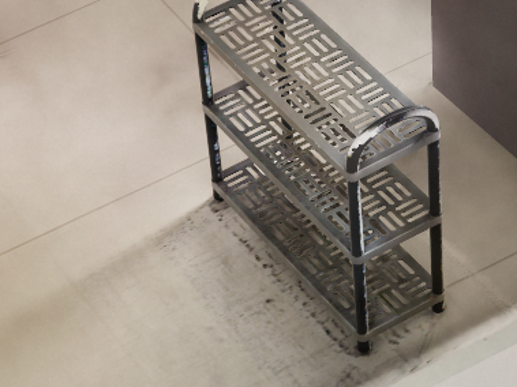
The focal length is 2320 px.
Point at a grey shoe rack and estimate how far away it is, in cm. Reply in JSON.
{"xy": [345, 244], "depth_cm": 431.7}
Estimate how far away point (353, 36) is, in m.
5.146
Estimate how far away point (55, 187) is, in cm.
490.7
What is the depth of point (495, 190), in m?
4.752
